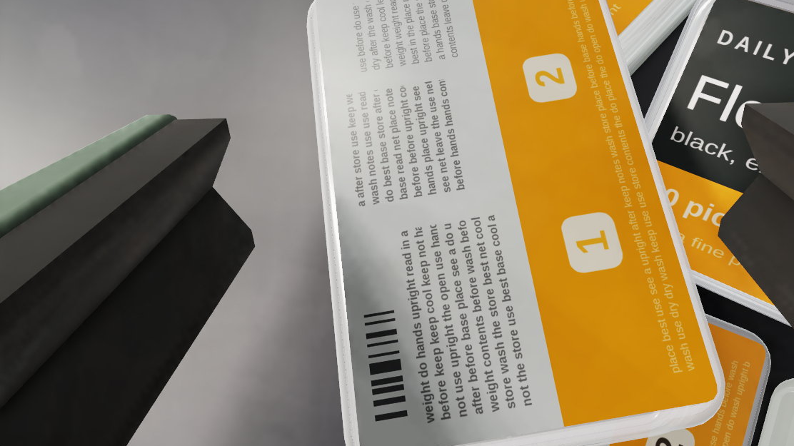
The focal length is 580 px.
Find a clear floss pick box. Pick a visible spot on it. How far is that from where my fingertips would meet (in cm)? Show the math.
Where the fingertips would meet: at (481, 150), depth ~ 10.0 cm
Clear floss pick box: at (478, 267), depth ~ 8.8 cm
Ahead = object depth - fingertip depth = 8.8 - 10.0 = -1.2 cm
Right of the fingertips ~ -0.1 cm
Down from the fingertips ~ 2.0 cm
Distance = sqrt(ahead**2 + right**2 + down**2) = sqrt((-1.2)**2 + (-0.1)**2 + 2.0**2) = 2.3 cm
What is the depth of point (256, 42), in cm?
17.5
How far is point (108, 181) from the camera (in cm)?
6.4
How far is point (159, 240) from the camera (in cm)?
7.3
